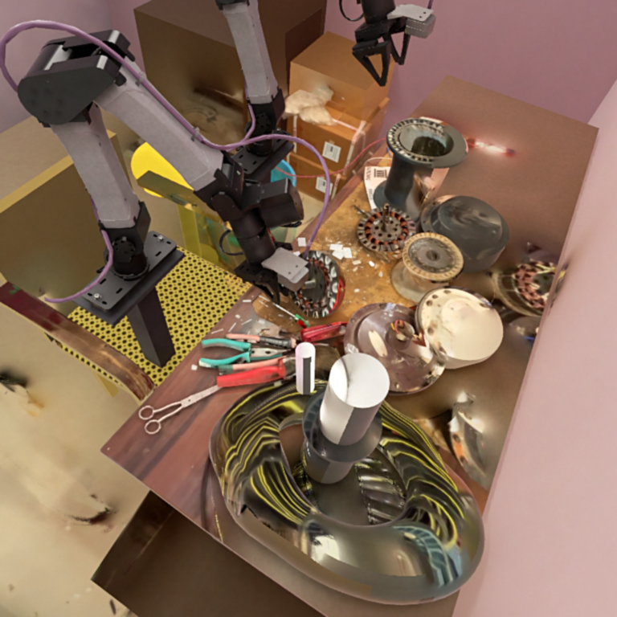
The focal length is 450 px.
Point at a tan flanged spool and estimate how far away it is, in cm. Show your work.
Location: (433, 260)
Edge pixels: (392, 286), (454, 244)
Span in the image = sqrt((454 - 392)**2 + (286 - 244)**2) = 75 px
Physical span ~ 15.2 cm
Depth = focal length * physical span / span in the image = 450 * 15.2 / 75 = 91.2 cm
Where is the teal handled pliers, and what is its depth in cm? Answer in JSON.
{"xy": [268, 354], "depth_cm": 83.2}
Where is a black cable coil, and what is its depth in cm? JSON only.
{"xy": [395, 557], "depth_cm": 56.2}
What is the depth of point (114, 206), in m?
0.714
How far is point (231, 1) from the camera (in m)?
0.825
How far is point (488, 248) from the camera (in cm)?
98.0
